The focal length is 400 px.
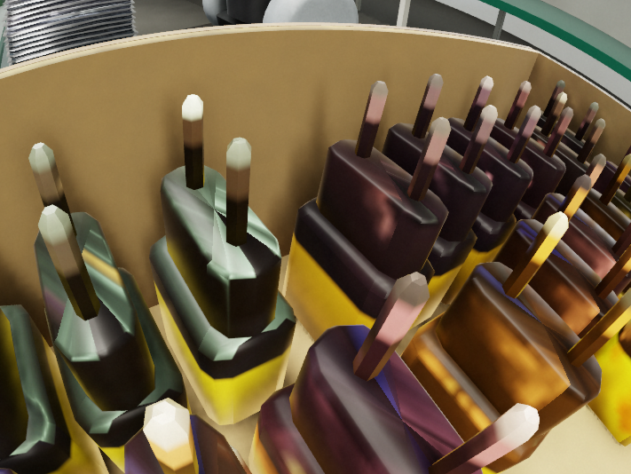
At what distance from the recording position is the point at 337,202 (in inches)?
3.89

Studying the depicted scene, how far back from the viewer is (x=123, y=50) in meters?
0.067

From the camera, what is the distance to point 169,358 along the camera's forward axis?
0.228ft

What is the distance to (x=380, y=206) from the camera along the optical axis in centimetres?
8.7

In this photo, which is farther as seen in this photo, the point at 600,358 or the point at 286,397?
the point at 600,358

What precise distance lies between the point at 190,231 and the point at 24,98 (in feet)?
0.141

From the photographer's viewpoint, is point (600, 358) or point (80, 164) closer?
point (80, 164)

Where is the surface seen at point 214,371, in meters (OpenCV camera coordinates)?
(-0.020, 0.026, 0.075)

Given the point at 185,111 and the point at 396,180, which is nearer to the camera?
the point at 185,111

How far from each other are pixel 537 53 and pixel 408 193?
139 millimetres

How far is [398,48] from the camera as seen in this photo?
0.366 feet

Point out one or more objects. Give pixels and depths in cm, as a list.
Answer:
- standing charger [392,452]: 4.5 cm

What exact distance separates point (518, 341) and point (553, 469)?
0.076m

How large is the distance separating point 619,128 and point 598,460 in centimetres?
13.5

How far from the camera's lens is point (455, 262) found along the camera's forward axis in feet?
0.366

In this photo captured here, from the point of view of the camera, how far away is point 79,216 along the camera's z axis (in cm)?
6.6

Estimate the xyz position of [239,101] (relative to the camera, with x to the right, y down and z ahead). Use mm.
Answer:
(-18, -33, 93)

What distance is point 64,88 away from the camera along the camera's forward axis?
0.211 ft
